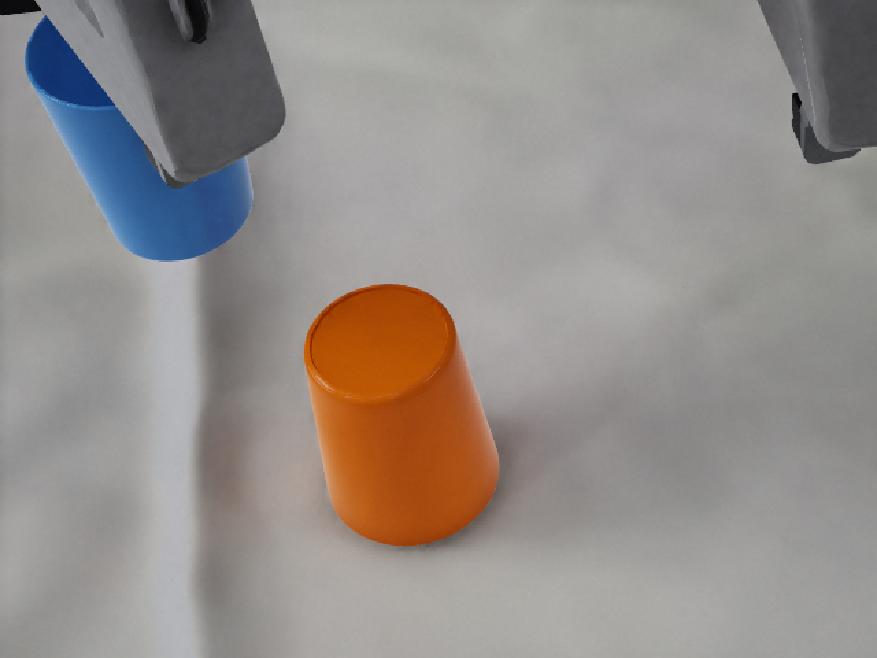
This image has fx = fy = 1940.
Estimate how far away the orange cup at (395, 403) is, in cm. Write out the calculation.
Actual span: about 9.6 cm
Endpoints: (366, 286), (430, 542)
Span in pixels = sqrt((430 - 366)^2 + (542 - 286)^2) = 264 px
Depth = focal length * actual span / span in pixels = 1940 * 9.6 / 264 = 70.5 cm
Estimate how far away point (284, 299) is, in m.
0.785
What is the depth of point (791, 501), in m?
0.692
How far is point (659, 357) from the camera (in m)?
0.739
